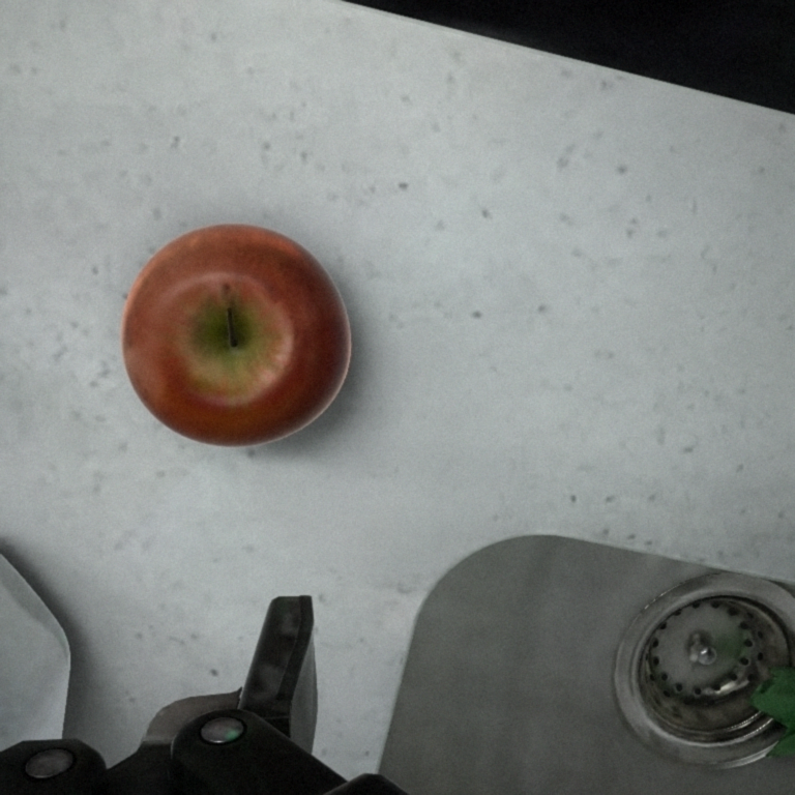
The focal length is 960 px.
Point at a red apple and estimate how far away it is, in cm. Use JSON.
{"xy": [227, 379], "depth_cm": 25.9}
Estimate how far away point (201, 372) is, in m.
0.257
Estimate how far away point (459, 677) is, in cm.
50.5
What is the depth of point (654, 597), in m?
0.500
